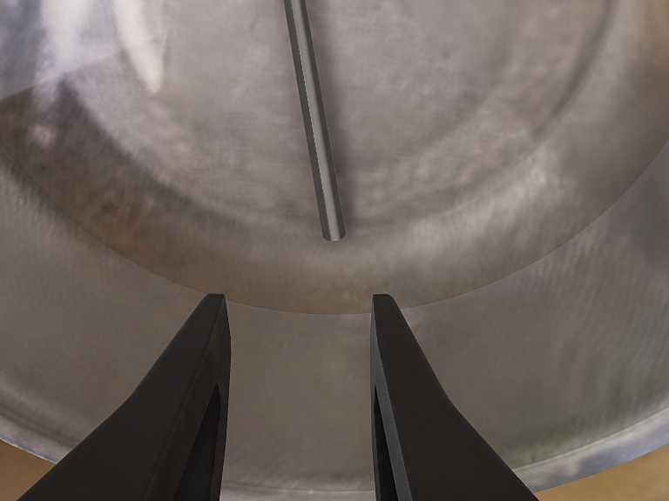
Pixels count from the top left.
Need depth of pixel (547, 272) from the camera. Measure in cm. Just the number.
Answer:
24.0
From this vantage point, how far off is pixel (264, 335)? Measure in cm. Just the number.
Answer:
25.6
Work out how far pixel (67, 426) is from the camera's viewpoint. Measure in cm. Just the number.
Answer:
22.2
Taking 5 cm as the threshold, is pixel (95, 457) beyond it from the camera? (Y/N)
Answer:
Y
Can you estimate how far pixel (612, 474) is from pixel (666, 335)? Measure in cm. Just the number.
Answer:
14.0
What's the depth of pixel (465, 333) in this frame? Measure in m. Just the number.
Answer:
0.248
